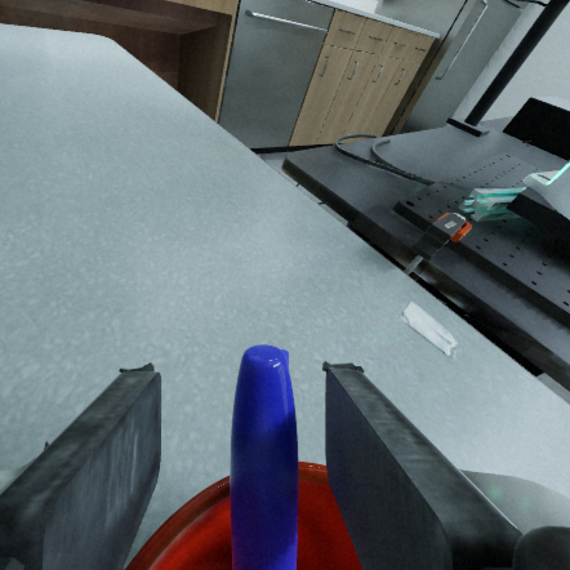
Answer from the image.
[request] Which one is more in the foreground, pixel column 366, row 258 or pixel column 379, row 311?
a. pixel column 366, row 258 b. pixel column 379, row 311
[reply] b
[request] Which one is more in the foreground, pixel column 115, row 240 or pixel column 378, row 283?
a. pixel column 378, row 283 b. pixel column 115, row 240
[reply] b
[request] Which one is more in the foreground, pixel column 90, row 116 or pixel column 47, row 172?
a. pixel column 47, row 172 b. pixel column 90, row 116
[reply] a
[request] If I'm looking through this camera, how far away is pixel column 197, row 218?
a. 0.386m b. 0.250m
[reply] b
